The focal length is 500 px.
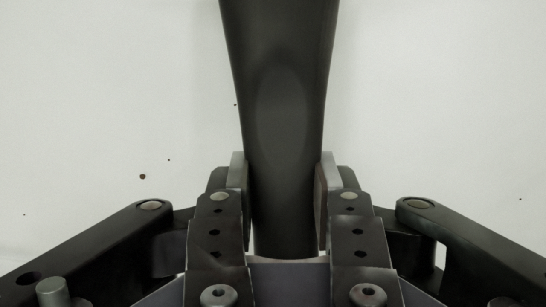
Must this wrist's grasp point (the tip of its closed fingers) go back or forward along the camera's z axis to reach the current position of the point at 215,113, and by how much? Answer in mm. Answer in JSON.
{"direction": "forward", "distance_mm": 57}

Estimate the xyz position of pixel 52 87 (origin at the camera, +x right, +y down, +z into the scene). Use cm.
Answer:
(-10.7, -3.2, 24.3)

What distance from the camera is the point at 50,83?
24.3cm

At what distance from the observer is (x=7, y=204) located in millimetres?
263

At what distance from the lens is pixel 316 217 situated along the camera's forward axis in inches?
6.36

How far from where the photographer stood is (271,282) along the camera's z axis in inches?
4.11

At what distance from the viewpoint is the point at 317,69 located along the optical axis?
16.9 cm

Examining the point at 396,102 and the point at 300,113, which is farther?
the point at 396,102

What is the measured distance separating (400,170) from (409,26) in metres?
0.07

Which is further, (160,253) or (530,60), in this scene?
(530,60)

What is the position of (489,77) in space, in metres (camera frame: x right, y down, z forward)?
(0.101, -0.036, 0.235)

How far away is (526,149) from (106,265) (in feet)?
0.69

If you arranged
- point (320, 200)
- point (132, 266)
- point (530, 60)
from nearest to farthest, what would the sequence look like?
point (132, 266), point (320, 200), point (530, 60)

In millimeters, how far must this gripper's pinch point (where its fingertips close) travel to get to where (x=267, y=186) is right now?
21

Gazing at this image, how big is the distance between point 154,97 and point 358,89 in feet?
0.32

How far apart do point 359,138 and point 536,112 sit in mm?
84

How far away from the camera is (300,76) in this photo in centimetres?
16.6

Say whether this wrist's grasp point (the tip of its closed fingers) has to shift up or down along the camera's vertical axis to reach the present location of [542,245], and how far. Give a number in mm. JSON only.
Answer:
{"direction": "down", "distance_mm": 40}

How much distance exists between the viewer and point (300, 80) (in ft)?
0.55

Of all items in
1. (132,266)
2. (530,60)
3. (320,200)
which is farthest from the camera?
(530,60)

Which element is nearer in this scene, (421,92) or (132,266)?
(132,266)

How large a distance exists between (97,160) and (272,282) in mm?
175

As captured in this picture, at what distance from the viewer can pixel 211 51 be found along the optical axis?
236mm

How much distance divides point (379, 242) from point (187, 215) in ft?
0.19

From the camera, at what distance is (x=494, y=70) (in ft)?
0.77

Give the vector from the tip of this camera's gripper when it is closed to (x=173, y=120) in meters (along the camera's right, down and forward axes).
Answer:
(-0.052, -0.024, 0.059)

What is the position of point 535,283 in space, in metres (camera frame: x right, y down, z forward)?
(0.053, 0.026, 0.102)
